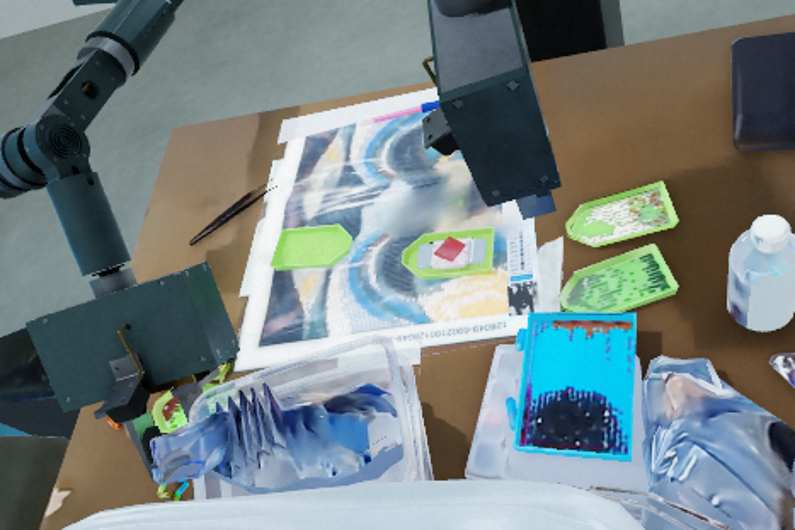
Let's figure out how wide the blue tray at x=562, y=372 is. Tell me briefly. 8.2 cm wide.
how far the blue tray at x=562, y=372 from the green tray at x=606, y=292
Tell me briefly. 8.8 cm or so.
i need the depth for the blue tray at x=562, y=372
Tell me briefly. Maybe 48.0 cm.
